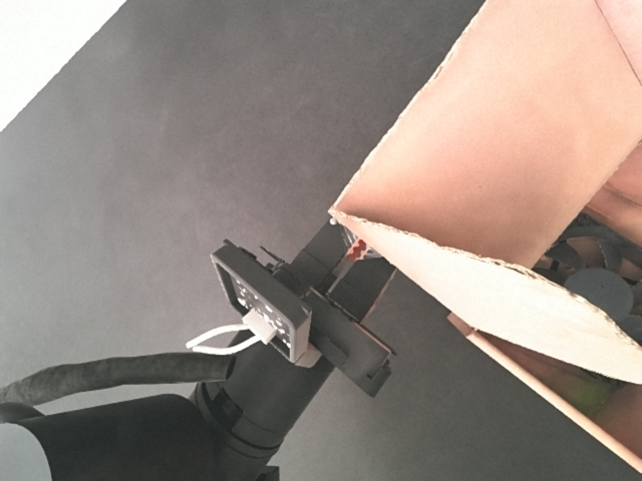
| closer to viewer the surface at x=96, y=402 vs the surface at x=532, y=454 | The surface at x=532, y=454. |
| depth of the surface at x=314, y=151 | 12 inches. |
| the surface at x=96, y=402 to the surface at x=534, y=386 straight line | 18 inches. |
| the surface at x=374, y=419 z distance from camera | 10 inches. |
| the surface at x=518, y=138 range from camera | 6 inches. |
| depth separation the surface at x=534, y=386 to the surface at x=380, y=101 | 6 inches. |
